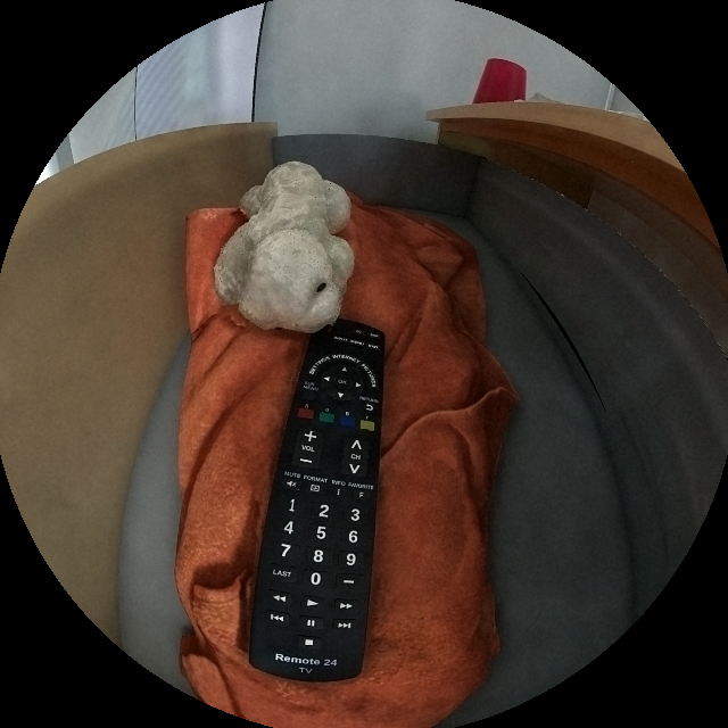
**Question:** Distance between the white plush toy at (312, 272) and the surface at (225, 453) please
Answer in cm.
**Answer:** Roughly 10.5 cm

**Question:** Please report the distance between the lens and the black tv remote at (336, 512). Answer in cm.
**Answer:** Roughly 10.0 cm

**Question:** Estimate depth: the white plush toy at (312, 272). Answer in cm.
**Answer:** Roughly 13.0 cm

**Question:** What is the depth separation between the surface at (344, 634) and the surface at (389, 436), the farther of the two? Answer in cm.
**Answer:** Roughly 8.2 cm

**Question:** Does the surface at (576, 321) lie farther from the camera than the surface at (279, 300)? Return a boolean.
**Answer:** True

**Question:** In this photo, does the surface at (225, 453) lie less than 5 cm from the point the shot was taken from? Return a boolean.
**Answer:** False

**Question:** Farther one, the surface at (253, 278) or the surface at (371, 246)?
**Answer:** The surface at (371, 246)

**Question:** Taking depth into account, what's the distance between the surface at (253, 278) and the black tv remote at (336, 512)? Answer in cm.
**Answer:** Roughly 12.0 cm

